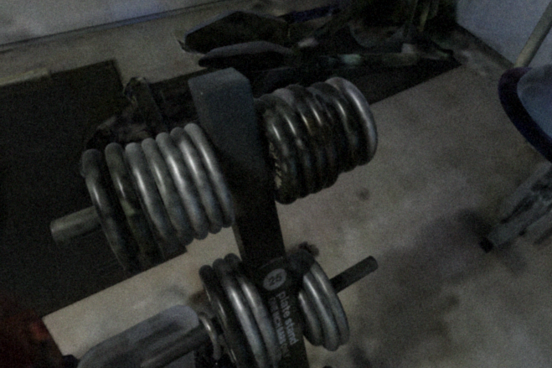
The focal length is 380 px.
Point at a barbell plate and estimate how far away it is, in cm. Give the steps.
Location: (322, 278)
Endpoints: (301, 249), (349, 339)
Apparent size = √((349 - 301)² + (339 - 249)²) = 102 px
Actual size ≈ 14.8 cm
Distance = focal length × actual size / apparent size = 380 × 14.8 / 102 = 55.1 cm
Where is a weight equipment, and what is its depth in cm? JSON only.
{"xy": [219, 308], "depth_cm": 46.1}
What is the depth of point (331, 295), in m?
0.546
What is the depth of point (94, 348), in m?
0.847
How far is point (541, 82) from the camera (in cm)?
108.1
